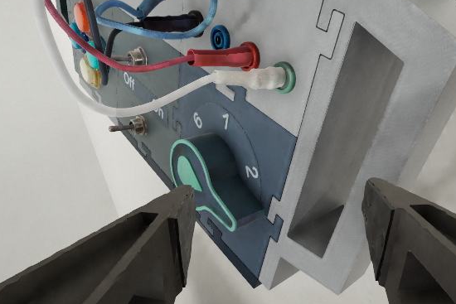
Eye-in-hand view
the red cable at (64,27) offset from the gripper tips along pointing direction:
0.047 meters
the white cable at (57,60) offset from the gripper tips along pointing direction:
0.014 meters
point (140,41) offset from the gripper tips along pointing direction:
0.178 meters
